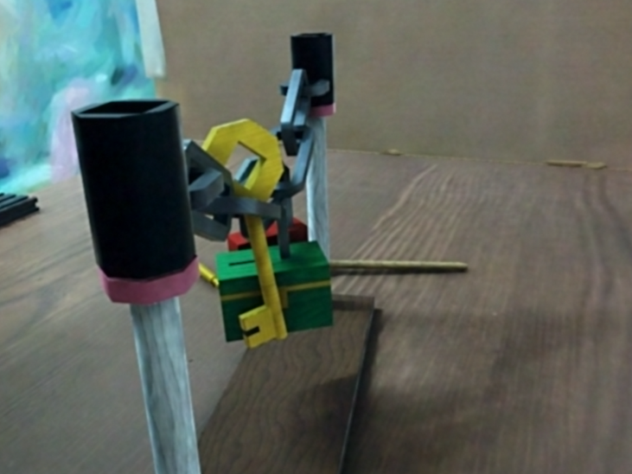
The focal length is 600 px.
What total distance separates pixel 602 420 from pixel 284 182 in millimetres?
220

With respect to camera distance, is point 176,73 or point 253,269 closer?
point 253,269

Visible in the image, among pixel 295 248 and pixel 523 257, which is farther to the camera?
pixel 523 257

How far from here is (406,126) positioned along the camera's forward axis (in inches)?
33.33

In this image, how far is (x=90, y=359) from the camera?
1.348 ft

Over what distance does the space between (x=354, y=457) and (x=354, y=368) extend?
0.213ft

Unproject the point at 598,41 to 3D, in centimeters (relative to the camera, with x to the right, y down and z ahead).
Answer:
(34.0, -23.6, 71.9)

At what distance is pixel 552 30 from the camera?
2.405ft

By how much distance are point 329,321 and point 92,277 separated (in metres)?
0.30

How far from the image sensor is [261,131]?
25.2 centimetres

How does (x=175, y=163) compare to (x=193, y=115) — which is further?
(x=193, y=115)

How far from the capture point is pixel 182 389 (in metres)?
0.18

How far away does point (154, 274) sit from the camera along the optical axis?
161 millimetres

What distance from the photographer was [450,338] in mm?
422

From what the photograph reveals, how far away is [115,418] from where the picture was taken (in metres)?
0.35

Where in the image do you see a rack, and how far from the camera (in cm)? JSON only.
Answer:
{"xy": [260, 429], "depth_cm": 32.7}

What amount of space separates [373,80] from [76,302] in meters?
0.53

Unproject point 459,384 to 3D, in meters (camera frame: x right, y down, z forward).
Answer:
(0.088, 0.090, 0.375)

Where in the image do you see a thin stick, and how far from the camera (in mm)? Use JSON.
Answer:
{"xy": [379, 265], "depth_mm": 515}
